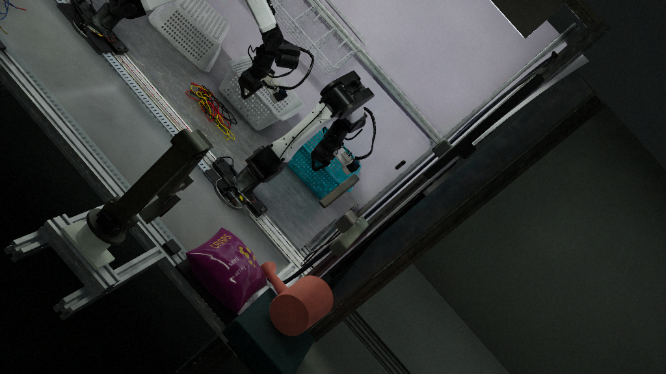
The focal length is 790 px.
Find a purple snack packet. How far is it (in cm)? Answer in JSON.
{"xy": [238, 282], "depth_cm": 174.8}
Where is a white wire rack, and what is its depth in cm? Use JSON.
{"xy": [313, 44], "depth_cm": 274.8}
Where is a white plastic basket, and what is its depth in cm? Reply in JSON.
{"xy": [211, 28], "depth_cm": 270.3}
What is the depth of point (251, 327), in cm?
169.4
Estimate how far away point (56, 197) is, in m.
2.91
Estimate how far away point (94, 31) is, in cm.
220.6
